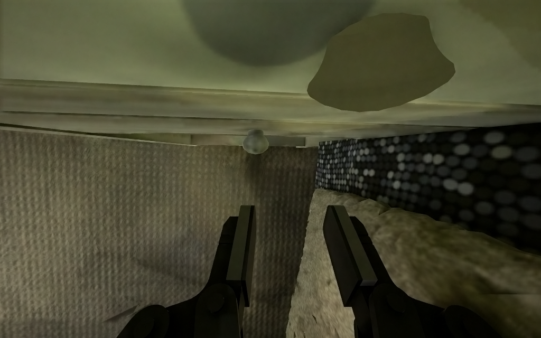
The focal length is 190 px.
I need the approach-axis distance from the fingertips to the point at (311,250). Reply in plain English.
The point at (311,250) lies ahead of the gripper tips, along the gripper axis, by 65 millimetres.

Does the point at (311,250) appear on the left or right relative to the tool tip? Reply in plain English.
Measured against the claw, the point at (311,250) lies right.

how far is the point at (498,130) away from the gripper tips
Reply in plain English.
Right now, the point at (498,130) is 114 millimetres from the gripper tips.

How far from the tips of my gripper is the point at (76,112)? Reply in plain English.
Measured at the fingertips, my distance to the point at (76,112) is 103 millimetres.

